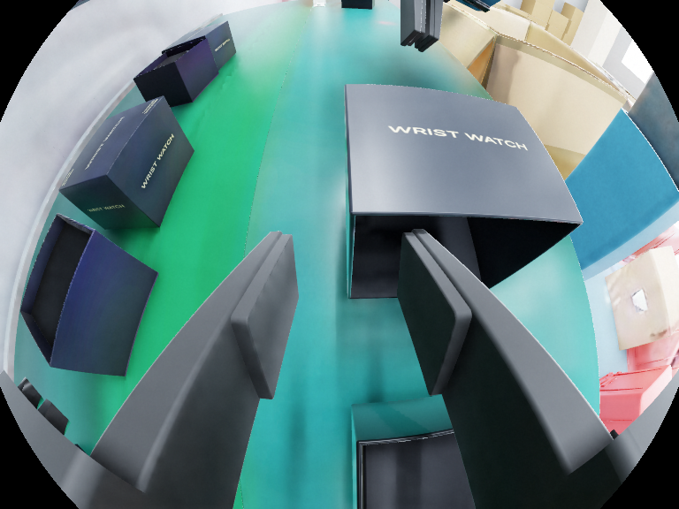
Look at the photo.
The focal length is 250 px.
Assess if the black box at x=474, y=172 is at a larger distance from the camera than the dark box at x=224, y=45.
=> Nope
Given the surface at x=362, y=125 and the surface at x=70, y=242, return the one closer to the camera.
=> The surface at x=362, y=125
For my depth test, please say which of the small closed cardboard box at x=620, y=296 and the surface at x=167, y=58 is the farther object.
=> The small closed cardboard box at x=620, y=296
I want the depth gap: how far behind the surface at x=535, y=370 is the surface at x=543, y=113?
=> 30.6 centimetres
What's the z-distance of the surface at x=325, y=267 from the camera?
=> 15.7 centimetres
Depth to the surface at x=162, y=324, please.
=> 14.2 centimetres
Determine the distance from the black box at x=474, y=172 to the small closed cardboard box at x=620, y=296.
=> 168.2 centimetres
